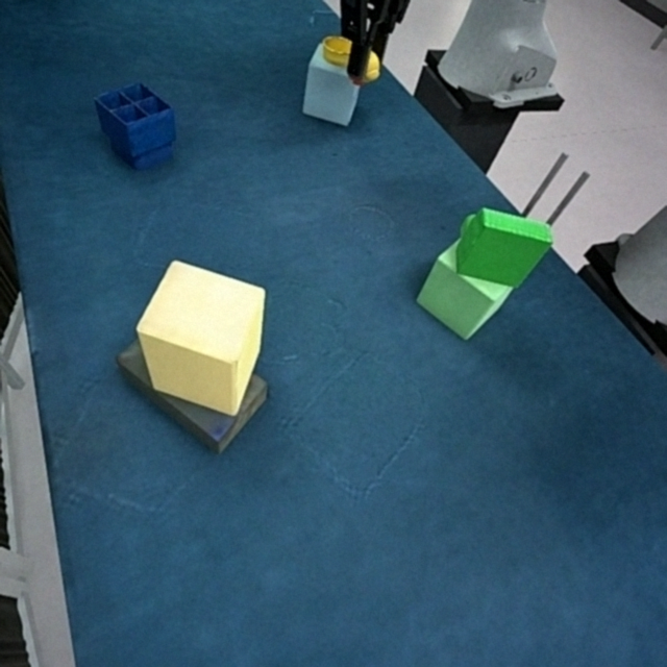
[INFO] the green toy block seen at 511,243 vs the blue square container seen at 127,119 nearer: green toy block
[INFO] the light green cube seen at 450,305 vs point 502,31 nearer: light green cube seen at 450,305
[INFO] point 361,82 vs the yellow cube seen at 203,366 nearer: yellow cube seen at 203,366
